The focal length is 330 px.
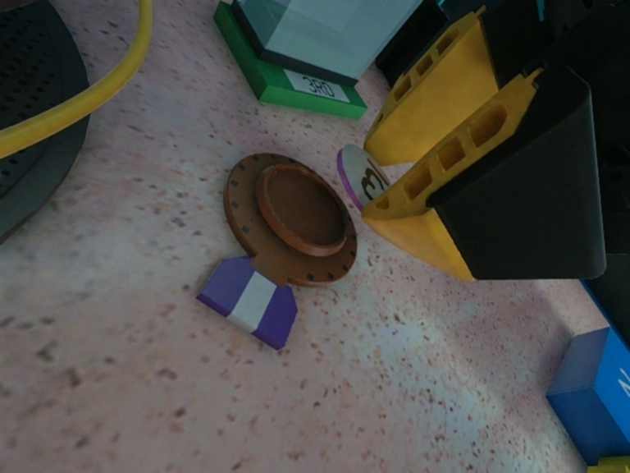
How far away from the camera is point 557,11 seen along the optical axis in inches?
4.08

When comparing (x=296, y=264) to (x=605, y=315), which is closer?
(x=296, y=264)

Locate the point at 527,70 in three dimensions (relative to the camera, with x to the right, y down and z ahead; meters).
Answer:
(0.051, -0.040, 0.079)

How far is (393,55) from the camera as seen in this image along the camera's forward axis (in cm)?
35.5

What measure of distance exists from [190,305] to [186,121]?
8.7 cm

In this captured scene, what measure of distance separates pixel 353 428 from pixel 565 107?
115 millimetres

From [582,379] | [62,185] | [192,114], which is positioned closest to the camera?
[62,185]

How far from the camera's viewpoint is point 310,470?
10.3cm

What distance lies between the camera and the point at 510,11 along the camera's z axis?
0.109 m

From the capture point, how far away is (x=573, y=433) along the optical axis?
204 mm

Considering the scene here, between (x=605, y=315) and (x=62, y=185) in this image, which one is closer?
(x=62, y=185)

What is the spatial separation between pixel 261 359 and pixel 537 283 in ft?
1.030

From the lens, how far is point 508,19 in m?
0.111

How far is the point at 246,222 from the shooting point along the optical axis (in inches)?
5.17

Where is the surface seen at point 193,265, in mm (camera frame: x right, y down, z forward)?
(-42, 10, 114)

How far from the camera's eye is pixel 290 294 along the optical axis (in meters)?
0.126

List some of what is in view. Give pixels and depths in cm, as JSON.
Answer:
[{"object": "plinth", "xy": [277, 84], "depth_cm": 18.9}, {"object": "bronze medal", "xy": [284, 202], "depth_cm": 14.5}]

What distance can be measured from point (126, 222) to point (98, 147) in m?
0.032
